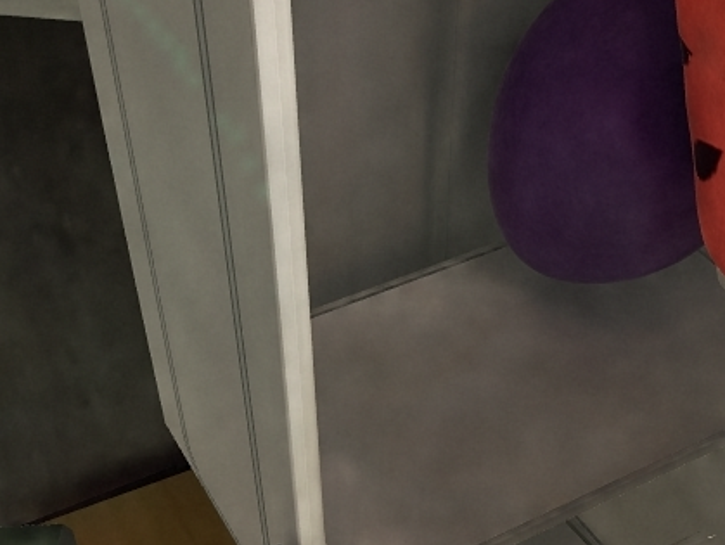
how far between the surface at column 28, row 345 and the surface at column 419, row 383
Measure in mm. Close to 1224 millimetres.
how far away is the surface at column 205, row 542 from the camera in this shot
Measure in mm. I'd say 1445 millimetres.
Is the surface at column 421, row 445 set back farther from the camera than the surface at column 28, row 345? No
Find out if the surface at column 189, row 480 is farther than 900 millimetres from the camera Yes
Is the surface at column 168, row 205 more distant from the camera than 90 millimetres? Yes
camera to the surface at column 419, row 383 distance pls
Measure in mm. Roughly 261 millimetres.
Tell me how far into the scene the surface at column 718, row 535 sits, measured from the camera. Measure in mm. Roughly 299 millimetres.
